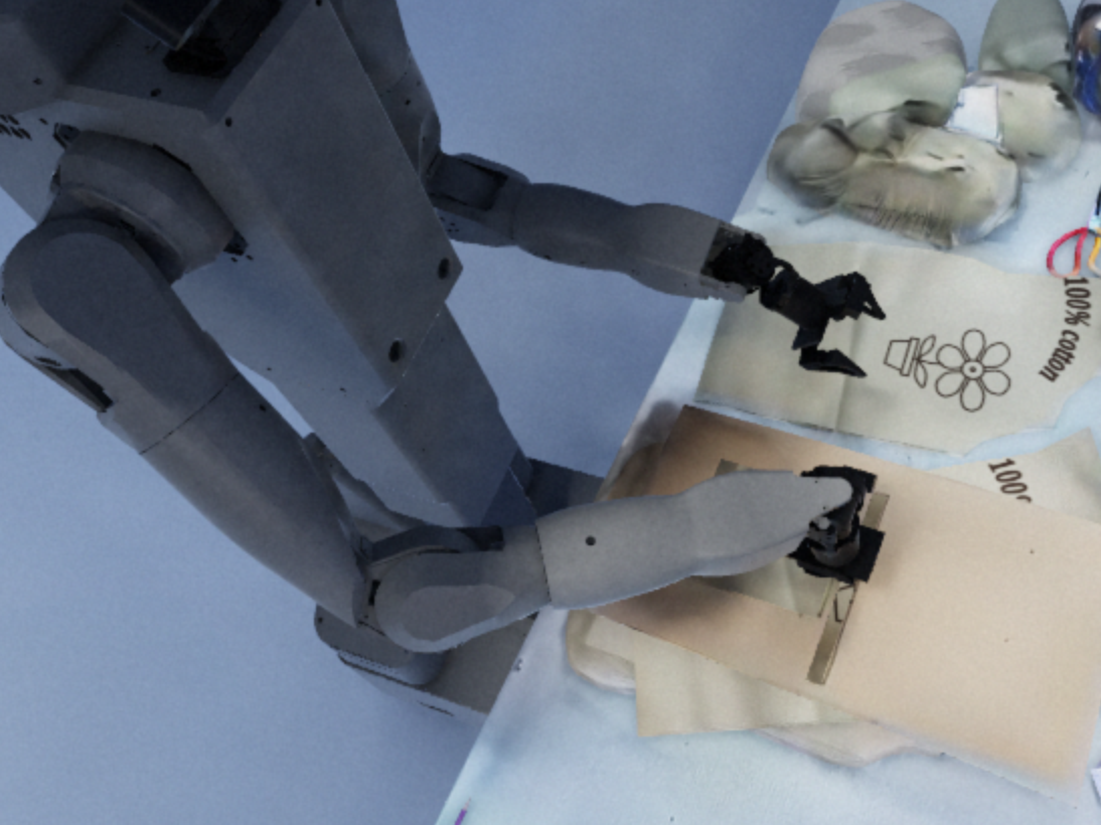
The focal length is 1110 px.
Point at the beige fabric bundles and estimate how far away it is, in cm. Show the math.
Location: (916, 159)
Edges: (775, 142), (1017, 205)
Span in pixels = √((1017 − 775)² + (205 − 142)²) = 250 px
Real span ≈ 40.4 cm
Distance = focal length × real span / span in pixels = 1110 × 40.4 / 250 = 179.4 cm
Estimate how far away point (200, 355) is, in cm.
98.9
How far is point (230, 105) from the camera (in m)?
0.916
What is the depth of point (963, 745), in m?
1.264
